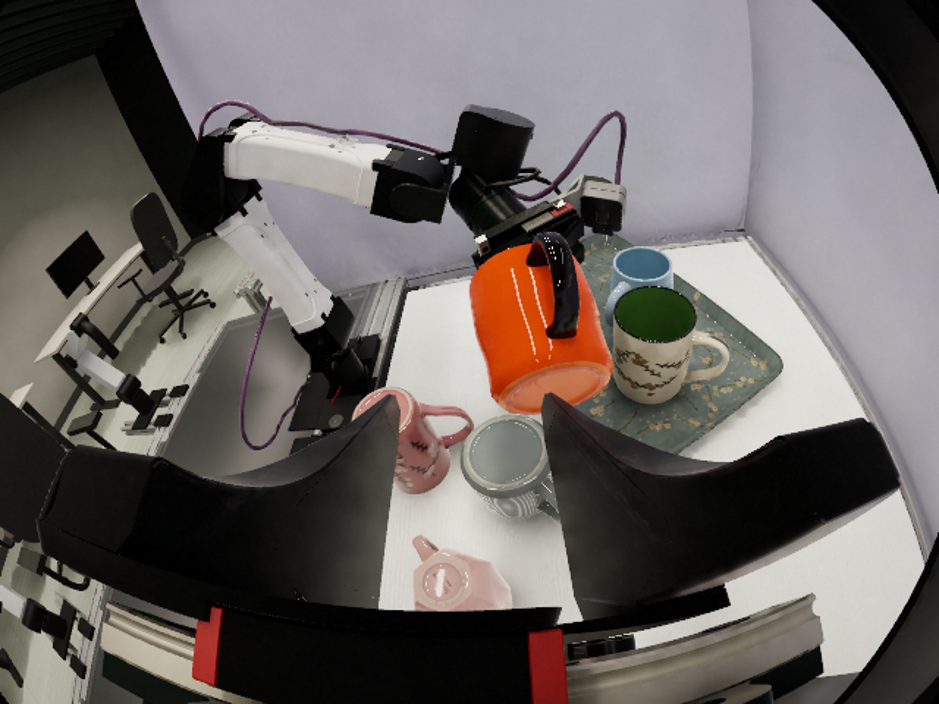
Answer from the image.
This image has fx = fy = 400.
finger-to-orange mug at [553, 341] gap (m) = 0.09
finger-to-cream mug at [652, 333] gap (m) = 0.45
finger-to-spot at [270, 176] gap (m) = 0.37
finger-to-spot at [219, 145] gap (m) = 0.39
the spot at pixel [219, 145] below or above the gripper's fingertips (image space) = above
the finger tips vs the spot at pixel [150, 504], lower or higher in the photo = higher
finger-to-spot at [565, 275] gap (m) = 0.10
